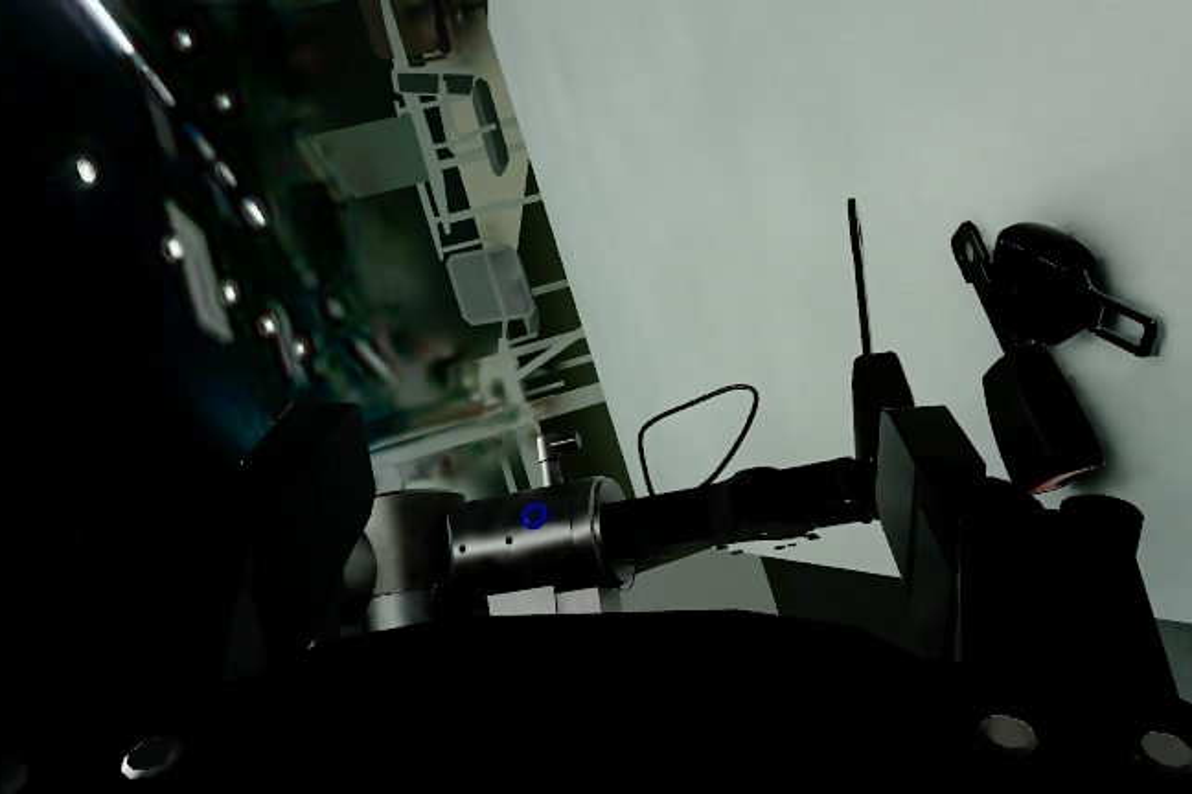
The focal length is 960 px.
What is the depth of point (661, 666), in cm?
7.5
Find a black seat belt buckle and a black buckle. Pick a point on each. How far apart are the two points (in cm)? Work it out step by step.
Black seat belt buckle: pixel (885, 375), depth: about 44.2 cm
Black buckle: pixel (1045, 283), depth: about 46.0 cm
Difference across the image: about 9.2 cm
Depth difference = 46.0 - 44.2 = 1.8 cm
Total distance = sqrt(difference across the image^2 + depth difference^2) = sqrt(9.2^2 + 1.8^2) = 9.4 cm
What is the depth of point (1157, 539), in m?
0.479
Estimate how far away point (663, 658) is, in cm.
7.6
